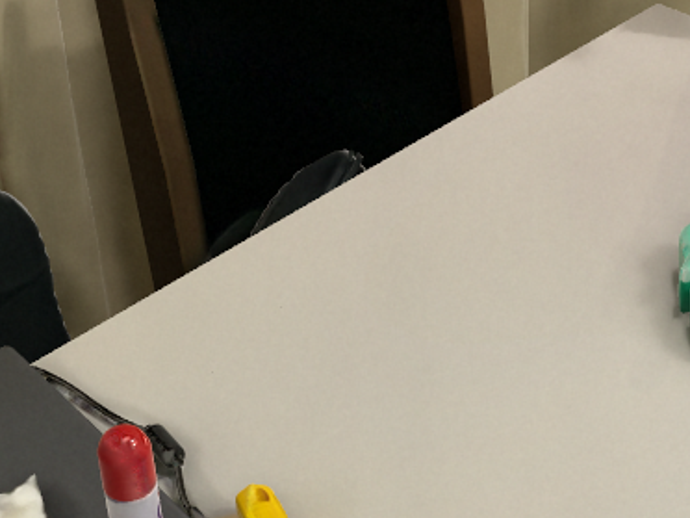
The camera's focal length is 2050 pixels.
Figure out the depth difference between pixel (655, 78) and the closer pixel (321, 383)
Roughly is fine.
27 cm.
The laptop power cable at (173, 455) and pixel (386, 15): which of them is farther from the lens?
Pixel (386, 15).
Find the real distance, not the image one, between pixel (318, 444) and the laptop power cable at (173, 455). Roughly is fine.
8 cm.
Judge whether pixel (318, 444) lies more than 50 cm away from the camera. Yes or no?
Yes.
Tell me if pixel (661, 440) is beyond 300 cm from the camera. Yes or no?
No.
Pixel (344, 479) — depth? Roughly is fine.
117 cm.
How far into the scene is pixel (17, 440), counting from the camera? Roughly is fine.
119 cm.
